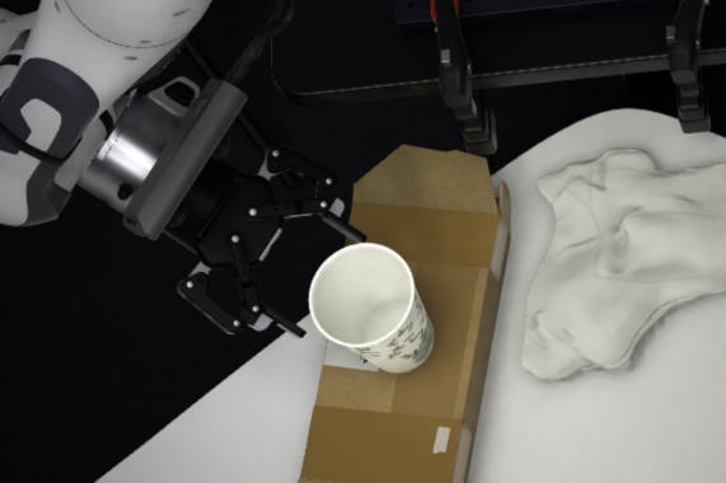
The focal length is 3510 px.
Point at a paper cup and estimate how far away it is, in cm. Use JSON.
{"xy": [343, 291], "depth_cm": 281.9}
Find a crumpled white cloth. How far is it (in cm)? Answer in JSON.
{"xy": [582, 314], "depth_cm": 286.7}
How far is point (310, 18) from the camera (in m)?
2.890
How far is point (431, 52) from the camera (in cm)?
286.0
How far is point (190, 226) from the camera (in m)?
2.743
